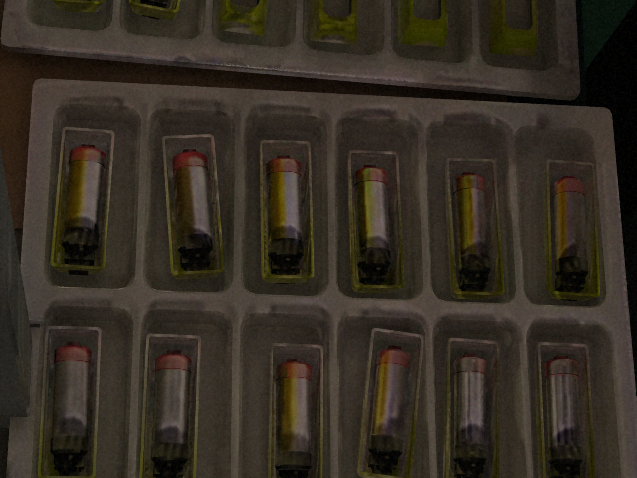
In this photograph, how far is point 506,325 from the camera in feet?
2.430

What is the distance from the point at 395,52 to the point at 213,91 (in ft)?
0.374

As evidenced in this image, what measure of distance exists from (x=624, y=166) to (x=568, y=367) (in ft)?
0.805

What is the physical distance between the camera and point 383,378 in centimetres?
72.1

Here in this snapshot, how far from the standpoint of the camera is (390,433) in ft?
2.331

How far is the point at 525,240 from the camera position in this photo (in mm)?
775

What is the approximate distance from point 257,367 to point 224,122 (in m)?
0.135

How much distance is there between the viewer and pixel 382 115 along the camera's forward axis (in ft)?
2.520

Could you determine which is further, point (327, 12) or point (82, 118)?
point (327, 12)

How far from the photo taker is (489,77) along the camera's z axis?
2.585ft

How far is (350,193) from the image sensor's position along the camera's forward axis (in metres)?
0.752

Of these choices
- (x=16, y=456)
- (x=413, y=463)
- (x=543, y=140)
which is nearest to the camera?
(x=16, y=456)

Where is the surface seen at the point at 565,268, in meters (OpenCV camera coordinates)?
(0.133, 0.016, 0.754)

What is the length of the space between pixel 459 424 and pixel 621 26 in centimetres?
36.8

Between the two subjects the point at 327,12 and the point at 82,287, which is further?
the point at 327,12

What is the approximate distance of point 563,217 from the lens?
2.506 feet

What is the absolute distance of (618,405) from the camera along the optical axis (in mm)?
733

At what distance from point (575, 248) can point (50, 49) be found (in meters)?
0.302

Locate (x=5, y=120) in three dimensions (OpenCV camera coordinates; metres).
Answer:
(-0.170, -0.064, 0.762)

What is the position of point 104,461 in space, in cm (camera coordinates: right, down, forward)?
(-10.8, 11.2, 70.5)

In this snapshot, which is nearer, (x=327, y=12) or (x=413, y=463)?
(x=413, y=463)

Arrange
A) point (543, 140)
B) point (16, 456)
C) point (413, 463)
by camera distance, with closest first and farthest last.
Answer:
point (16, 456) → point (413, 463) → point (543, 140)

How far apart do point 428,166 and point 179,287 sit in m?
0.155
